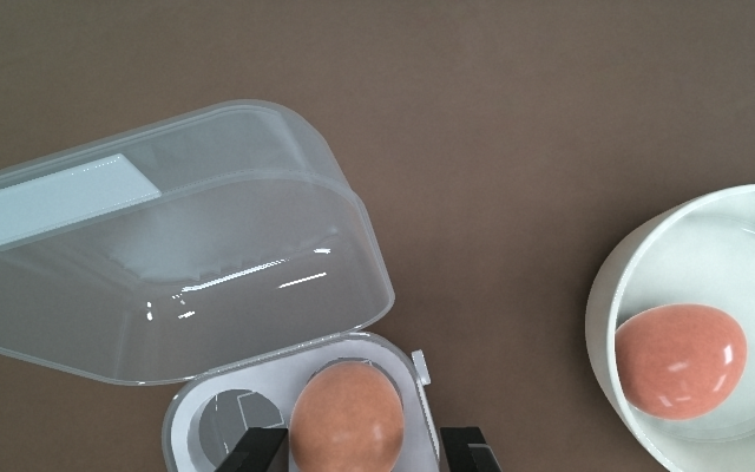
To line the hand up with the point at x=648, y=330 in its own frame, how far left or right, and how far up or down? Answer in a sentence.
Go 108mm right and 37mm up.
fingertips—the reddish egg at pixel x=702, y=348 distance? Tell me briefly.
My estimate: 126mm.
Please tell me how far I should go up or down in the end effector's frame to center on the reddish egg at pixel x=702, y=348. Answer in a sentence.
The gripper should go 33mm up.
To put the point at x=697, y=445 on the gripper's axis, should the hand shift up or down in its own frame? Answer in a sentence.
Go down.
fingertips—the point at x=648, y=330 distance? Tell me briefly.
My estimate: 116mm.
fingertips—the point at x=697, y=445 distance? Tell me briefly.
My estimate: 150mm.
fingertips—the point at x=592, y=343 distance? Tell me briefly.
My estimate: 101mm.
